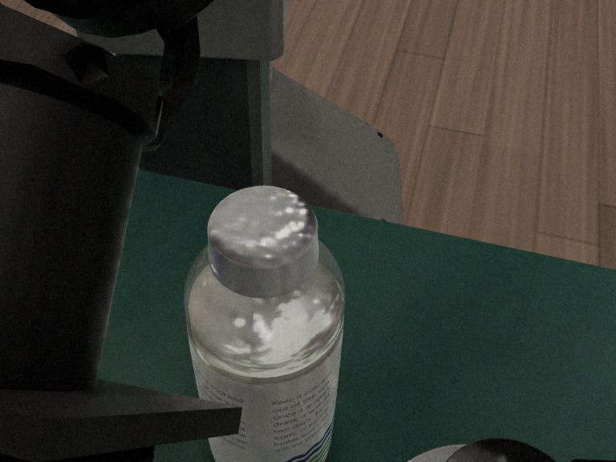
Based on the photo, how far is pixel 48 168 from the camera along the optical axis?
0.435 feet

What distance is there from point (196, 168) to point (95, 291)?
559 millimetres

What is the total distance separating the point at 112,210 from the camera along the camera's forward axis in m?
0.147

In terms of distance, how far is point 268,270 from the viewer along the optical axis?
0.803ft

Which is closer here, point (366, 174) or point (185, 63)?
point (185, 63)

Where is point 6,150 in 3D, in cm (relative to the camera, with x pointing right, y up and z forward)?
(-5.4, 1.4, 12.9)

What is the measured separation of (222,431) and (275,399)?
0.138 metres

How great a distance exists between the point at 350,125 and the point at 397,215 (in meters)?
0.160

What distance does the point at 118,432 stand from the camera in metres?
0.116

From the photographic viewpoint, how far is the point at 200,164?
2.259ft

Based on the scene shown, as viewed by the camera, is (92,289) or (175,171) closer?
(92,289)

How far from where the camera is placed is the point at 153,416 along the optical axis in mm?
125

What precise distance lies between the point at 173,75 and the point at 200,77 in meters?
0.436

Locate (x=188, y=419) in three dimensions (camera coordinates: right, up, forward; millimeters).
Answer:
(-23, -36, 137)

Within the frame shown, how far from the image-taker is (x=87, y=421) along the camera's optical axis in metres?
0.108

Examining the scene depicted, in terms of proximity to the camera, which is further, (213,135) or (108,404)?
(213,135)

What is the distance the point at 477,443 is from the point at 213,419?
0.082 metres

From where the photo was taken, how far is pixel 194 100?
631 mm

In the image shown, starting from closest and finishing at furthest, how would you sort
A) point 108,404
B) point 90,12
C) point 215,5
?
1. point 108,404
2. point 90,12
3. point 215,5

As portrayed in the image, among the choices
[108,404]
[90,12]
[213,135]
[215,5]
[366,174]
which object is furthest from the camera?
[366,174]

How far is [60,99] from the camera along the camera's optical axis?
13.8cm

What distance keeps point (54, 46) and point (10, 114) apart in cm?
1.5

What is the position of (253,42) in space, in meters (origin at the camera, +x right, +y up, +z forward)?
(-0.042, 0.148, 0.563)
